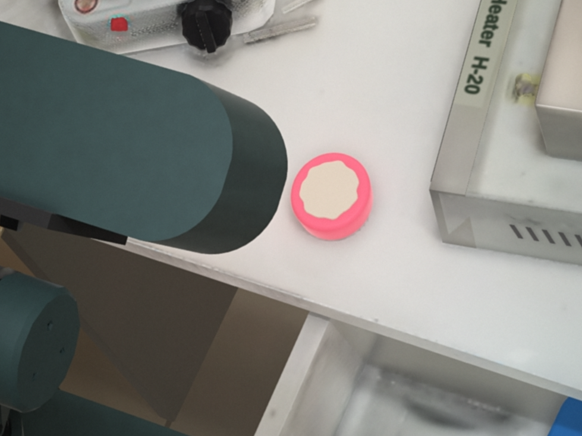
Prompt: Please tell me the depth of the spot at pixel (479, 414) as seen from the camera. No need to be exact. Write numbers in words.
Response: one hundred twenty-two centimetres

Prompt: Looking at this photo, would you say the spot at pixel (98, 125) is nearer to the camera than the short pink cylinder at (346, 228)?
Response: yes

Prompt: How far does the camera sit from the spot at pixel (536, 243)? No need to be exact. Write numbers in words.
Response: one hundred nine centimetres

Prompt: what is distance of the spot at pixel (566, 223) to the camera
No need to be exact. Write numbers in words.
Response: one hundred five centimetres

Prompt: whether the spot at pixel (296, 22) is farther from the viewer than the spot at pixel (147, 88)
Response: yes

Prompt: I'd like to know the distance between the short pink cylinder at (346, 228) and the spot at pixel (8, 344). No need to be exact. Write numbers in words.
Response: sixty-four centimetres

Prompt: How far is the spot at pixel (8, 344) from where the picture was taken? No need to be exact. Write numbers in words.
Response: fifty centimetres

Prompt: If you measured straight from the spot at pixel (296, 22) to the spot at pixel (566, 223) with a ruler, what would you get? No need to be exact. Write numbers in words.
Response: twenty-four centimetres

